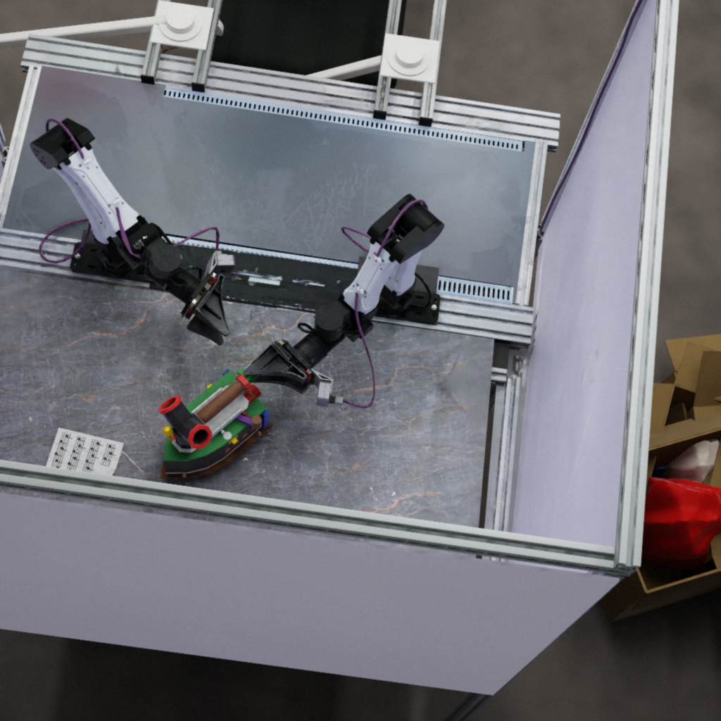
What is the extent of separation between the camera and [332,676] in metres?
3.436

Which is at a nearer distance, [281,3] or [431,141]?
[431,141]

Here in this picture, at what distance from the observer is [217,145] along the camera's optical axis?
3118mm

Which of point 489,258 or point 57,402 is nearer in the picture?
point 57,402

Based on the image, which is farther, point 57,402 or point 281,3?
point 281,3

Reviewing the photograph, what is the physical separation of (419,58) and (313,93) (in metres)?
0.263

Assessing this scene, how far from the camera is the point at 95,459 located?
2812mm

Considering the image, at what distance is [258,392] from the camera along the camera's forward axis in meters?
2.805

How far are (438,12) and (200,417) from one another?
4.077 ft

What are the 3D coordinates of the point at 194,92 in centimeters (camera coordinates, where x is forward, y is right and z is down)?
(317.0, -38.6, -62.4)

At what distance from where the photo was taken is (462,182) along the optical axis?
3.133m

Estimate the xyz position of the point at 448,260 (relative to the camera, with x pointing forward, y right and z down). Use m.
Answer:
(3.053, 0.198, -0.223)

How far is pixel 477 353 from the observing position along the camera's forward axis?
117.12 inches

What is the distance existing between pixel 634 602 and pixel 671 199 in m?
1.318

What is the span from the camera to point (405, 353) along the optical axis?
9.716ft

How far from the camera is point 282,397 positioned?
290.0cm

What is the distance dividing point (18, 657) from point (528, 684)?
4.214 ft
